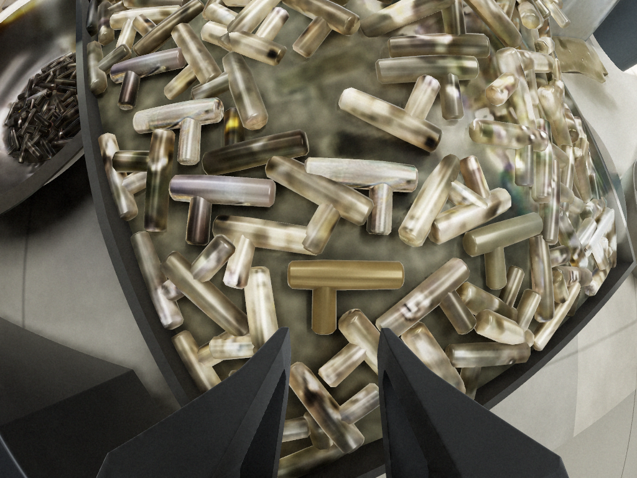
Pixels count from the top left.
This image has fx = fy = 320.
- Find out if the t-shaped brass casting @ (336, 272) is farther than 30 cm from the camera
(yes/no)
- no
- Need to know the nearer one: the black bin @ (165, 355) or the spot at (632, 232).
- the black bin @ (165, 355)
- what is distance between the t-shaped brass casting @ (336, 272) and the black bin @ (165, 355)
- 8 cm
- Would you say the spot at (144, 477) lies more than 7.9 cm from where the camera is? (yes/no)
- no
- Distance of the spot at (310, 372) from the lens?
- 13 cm
